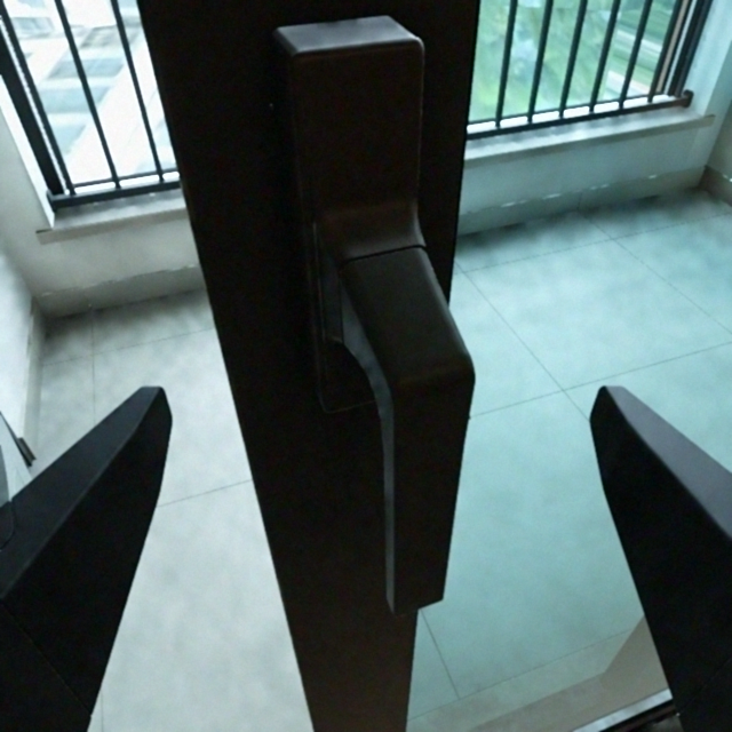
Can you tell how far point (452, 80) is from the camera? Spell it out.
fifteen centimetres
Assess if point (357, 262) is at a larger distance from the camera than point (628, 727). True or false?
false
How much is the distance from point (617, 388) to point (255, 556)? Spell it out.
one hundred twenty-four centimetres
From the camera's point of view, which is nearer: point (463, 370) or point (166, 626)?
point (463, 370)
